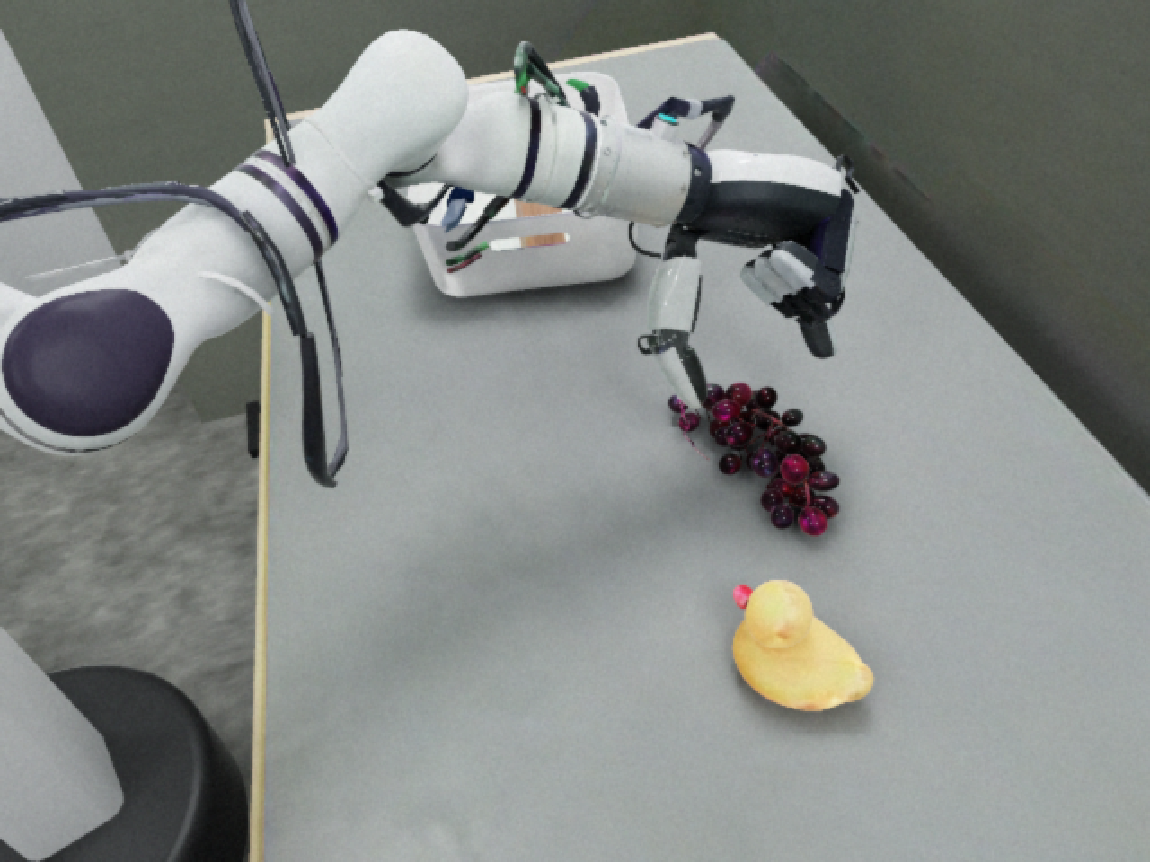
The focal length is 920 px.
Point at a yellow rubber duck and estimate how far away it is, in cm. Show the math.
Position in the image: (769, 629)
Endpoints: (734, 589), (834, 705)
Span in pixels = √((834 − 734)² + (705 − 589)²) = 153 px
Actual span ≈ 8.7 cm
Depth = focal length × actual span ÷ span in pixels = 920 × 8.7 ÷ 153 = 52.3 cm
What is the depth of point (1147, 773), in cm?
51.3
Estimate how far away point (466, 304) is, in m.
0.880
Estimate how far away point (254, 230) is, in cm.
42.0
